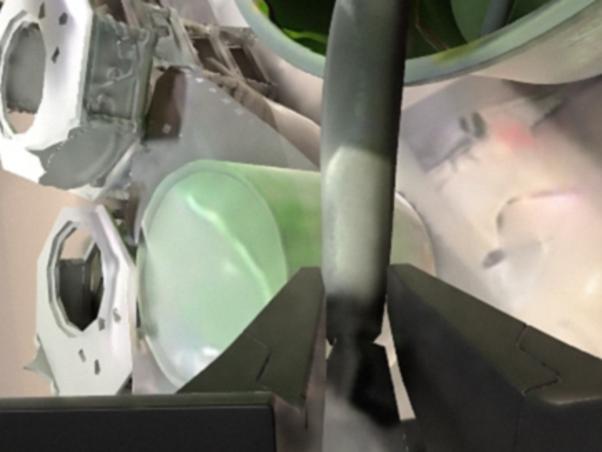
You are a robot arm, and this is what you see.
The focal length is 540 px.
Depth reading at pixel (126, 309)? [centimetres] 27.6 centimetres
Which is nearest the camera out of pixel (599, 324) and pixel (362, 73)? pixel (362, 73)
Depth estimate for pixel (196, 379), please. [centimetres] 6.3 centimetres
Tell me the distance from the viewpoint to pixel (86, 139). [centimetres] 25.0 centimetres
